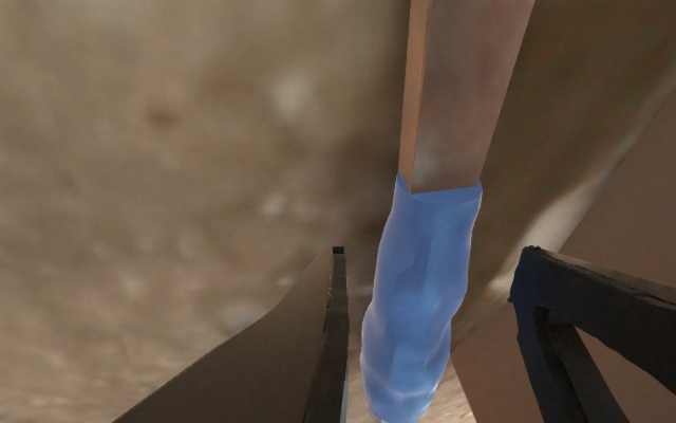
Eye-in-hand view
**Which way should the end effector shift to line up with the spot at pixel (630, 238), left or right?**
I'm going with right.

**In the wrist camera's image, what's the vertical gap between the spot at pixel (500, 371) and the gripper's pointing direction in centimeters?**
Just 6.8 centimeters down.

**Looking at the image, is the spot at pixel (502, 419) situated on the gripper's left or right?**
Right, as far as I can tell.

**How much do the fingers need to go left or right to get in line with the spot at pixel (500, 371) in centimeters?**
About 4.1 centimeters to the right.

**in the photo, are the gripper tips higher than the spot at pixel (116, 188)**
No.

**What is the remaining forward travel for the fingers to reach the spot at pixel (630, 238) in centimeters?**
About 1.3 centimeters, forward only.

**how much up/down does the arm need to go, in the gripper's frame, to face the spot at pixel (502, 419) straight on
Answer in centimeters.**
8.1 centimeters down in the tool frame.

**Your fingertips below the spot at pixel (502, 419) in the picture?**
No.

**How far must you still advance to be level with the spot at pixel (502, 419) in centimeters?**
1.3 centimeters.

